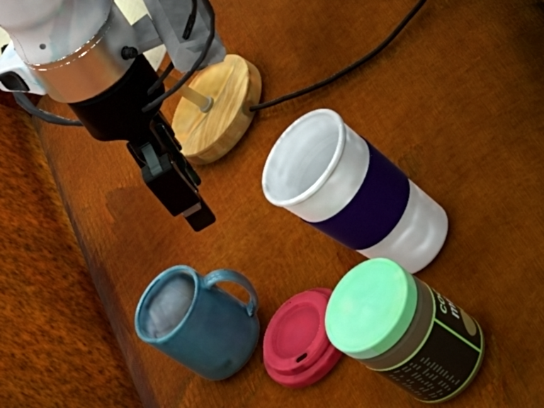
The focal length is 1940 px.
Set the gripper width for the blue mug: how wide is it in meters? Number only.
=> 0.11
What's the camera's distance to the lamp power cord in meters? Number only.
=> 1.88
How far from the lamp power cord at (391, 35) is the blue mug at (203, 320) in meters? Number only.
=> 0.35
